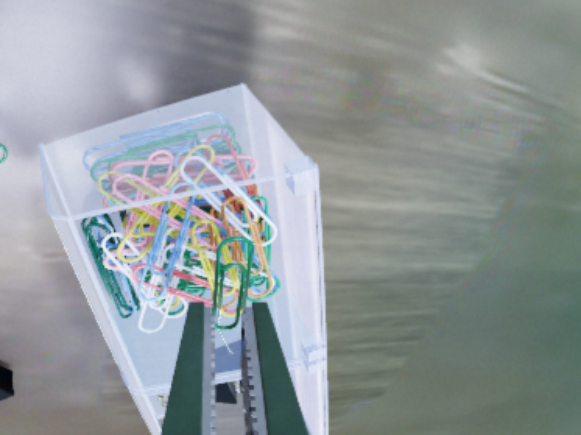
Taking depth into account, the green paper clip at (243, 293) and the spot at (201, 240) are 3.0 cm apart.
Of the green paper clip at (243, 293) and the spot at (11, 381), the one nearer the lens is the green paper clip at (243, 293).
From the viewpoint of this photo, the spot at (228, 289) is 21.1 cm away.
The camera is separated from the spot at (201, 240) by 19.3 cm.
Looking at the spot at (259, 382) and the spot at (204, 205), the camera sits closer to the spot at (259, 382).
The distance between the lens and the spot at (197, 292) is 22.8 cm.
